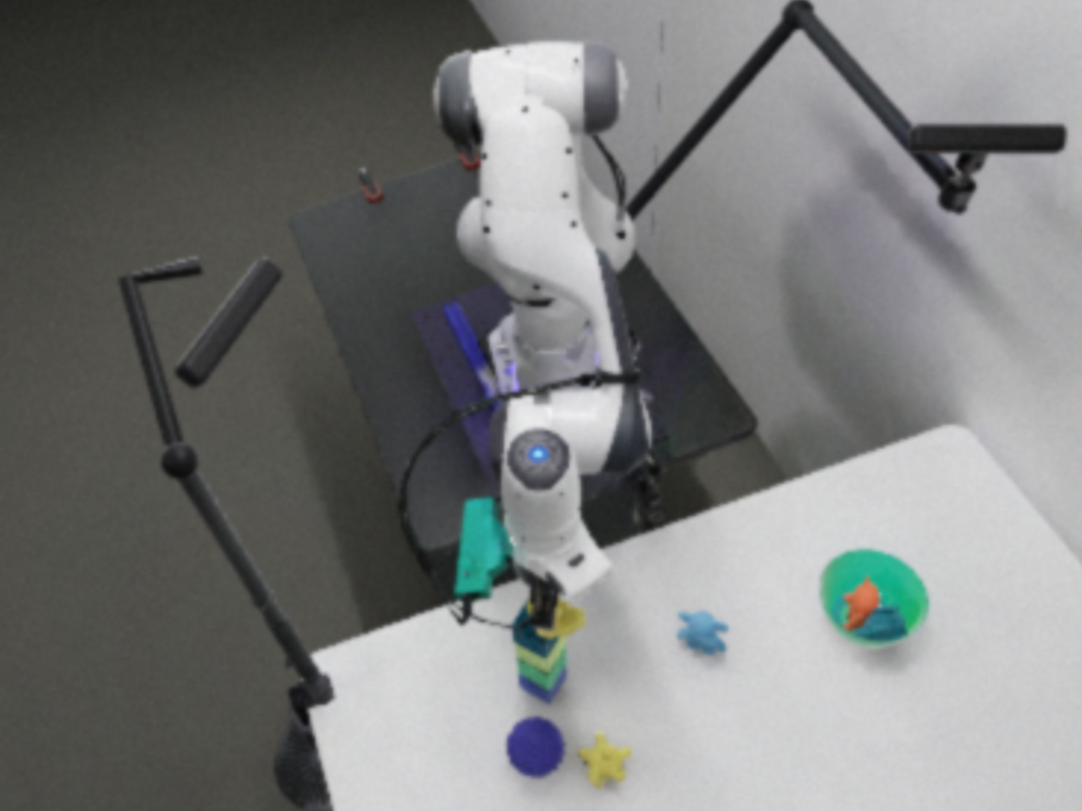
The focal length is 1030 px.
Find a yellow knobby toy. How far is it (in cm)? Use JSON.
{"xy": [605, 765], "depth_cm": 146.0}
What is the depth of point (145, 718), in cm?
244.2
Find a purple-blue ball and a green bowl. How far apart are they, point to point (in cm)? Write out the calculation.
Purple-blue ball: pixel (526, 753), depth ~ 145.8 cm
Green bowl: pixel (915, 603), depth ~ 154.2 cm
Gap in the image plane ~ 62.2 cm
Depth gap = 154.2 - 145.8 = 8.4 cm
Straight-line distance = sqrt(gap in the image plane**2 + depth gap**2) = sqrt(62.2**2 + 8.4**2) = 62.8 cm
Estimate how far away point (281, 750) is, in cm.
234.7
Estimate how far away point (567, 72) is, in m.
1.137
